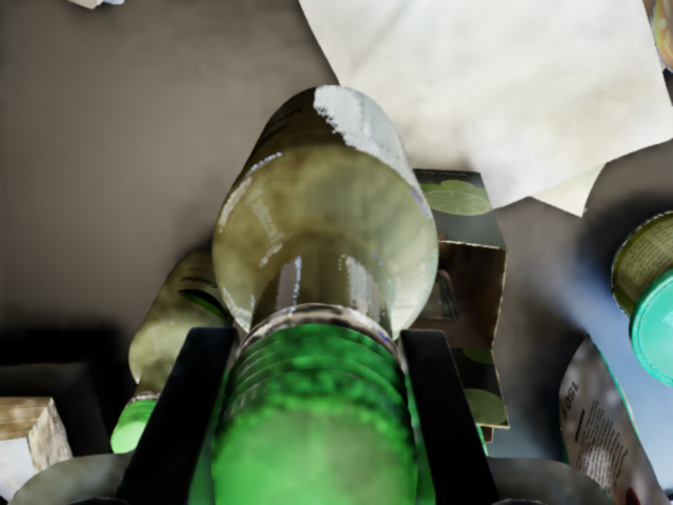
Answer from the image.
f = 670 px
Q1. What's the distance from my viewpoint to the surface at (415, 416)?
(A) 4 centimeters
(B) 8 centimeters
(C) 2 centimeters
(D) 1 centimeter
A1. B

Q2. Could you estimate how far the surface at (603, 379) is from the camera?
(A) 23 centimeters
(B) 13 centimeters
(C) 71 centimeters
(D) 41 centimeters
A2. D

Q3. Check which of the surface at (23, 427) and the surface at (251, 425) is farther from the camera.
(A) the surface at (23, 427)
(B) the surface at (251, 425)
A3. A

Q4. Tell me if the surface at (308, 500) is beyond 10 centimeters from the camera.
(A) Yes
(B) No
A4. B

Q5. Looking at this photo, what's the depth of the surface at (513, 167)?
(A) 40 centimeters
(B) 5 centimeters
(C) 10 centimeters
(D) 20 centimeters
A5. A

